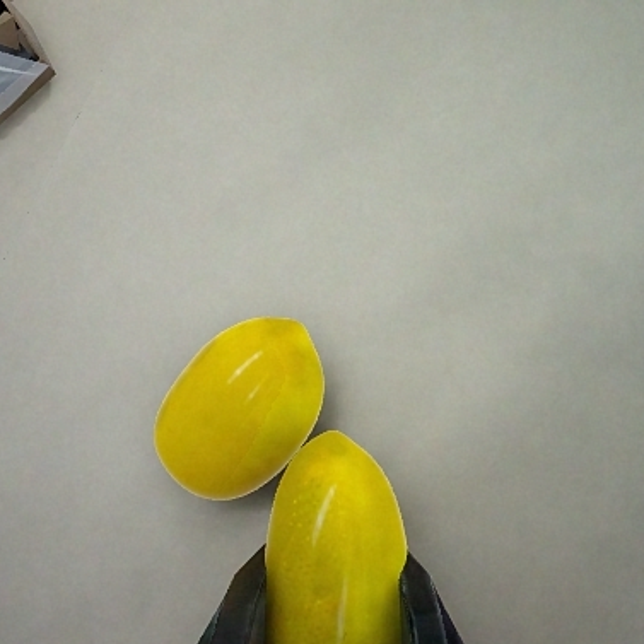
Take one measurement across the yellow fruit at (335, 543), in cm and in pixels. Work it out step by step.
Physical span ≈ 3.7 cm
Endpoints: (266, 542), (406, 545)
Span in pixels = sqrt((406 - 266)^2 + (545 - 542)^2) = 140 px
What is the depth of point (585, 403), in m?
0.148
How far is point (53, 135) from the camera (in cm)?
26.0
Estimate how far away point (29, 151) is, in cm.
25.9
